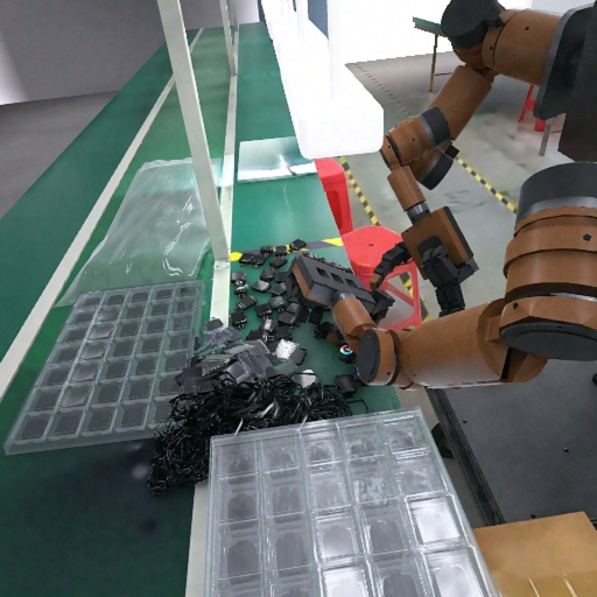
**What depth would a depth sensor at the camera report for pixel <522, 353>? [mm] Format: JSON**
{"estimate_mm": 456}

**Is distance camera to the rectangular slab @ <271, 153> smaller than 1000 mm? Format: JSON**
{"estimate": false}

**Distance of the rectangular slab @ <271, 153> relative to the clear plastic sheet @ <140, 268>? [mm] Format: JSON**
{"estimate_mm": 880}

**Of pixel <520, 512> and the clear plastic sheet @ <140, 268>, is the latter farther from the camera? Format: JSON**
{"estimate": true}

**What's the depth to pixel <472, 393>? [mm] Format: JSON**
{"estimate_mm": 1238}

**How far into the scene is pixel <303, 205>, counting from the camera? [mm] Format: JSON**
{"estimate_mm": 1441}

